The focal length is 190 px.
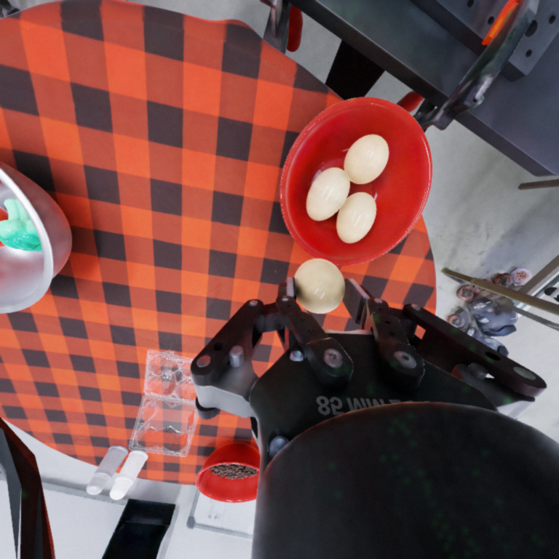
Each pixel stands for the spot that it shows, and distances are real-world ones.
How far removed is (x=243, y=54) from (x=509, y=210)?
4.746 feet

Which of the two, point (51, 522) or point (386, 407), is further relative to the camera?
point (51, 522)

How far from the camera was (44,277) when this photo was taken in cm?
21.3

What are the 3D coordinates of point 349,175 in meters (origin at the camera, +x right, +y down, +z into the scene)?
(0.079, -0.119, 0.216)

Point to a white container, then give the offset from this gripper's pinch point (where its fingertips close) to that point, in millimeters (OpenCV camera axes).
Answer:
(128,479), offset (-363, 429, 244)

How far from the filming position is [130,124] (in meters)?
0.225

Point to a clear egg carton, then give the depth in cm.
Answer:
(175, 418), 39.3 cm

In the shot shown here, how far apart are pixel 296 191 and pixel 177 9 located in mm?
1068

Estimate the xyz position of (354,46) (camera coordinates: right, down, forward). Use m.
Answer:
(0.079, -0.247, 0.201)

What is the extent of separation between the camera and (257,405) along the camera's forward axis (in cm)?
6.2

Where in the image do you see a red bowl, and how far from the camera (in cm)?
(215,484), 45.2 cm

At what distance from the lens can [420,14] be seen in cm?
18.2

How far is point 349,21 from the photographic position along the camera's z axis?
0.602ft

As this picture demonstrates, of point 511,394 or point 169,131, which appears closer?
point 511,394

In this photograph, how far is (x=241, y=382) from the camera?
0.074 metres

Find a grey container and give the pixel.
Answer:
(115, 458)

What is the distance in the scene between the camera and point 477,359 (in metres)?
0.082

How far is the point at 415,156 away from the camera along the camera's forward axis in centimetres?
20.2

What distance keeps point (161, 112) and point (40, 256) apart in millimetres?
273

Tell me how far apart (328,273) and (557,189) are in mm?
1624

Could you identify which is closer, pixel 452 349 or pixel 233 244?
pixel 452 349
